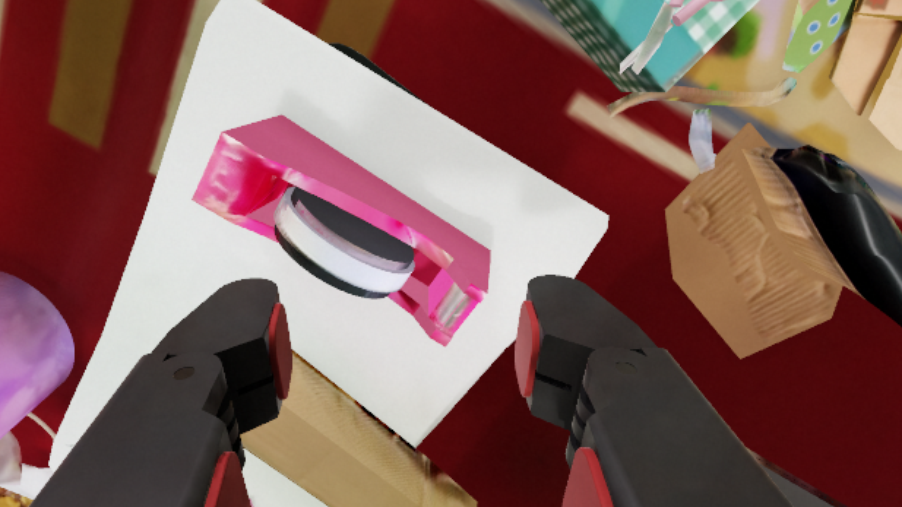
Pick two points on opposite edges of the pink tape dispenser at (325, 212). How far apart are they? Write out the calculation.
Actual size: about 16.8 cm
Endpoints: (216, 144), (476, 306)
Size in the image = sqrt((476 - 216)^2 + (306 - 144)^2) = 306 px
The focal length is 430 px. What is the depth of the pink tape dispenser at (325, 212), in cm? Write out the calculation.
Depth = focal length * actual size / size in the image = 430 * 16.8 / 306 = 23.6 cm
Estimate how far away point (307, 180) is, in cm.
24.0
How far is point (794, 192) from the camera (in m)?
0.45
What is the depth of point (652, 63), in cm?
36.0
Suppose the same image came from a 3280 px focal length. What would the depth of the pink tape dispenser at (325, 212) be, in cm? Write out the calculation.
Depth = focal length * actual size / size in the image = 3280 * 16.8 / 306 = 180.1 cm
